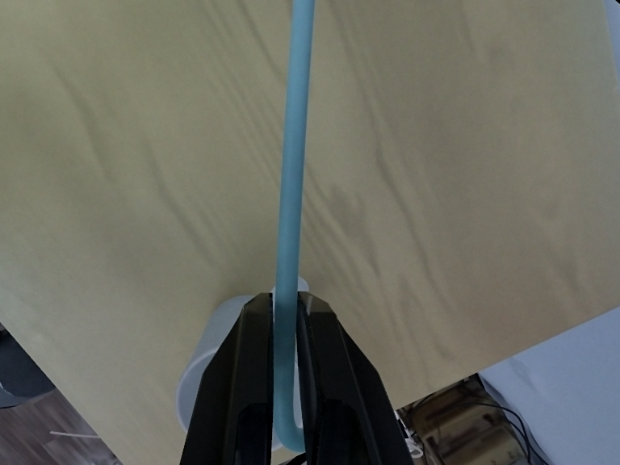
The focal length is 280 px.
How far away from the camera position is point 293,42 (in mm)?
94

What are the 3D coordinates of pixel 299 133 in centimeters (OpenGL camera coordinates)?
(-0.5, 3.2, -9.2)

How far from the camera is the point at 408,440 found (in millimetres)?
1163

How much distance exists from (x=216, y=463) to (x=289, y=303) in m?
0.049

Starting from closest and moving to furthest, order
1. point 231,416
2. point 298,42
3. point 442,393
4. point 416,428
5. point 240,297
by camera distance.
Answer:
1. point 231,416
2. point 298,42
3. point 240,297
4. point 416,428
5. point 442,393

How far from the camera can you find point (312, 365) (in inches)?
2.39

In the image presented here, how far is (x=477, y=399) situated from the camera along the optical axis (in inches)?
43.48

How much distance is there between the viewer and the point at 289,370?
9.2cm

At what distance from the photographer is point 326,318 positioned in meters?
0.074

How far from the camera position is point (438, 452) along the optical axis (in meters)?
1.038

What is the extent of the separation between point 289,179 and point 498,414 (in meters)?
1.304

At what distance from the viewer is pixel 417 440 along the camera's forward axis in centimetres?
119.8

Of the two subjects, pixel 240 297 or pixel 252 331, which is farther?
pixel 240 297

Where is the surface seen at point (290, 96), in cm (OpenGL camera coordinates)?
(-0.8, 4.5, -9.3)

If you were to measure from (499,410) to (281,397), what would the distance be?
127.8 centimetres

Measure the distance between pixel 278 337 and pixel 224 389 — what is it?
0.033 m

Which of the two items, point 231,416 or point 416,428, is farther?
point 416,428
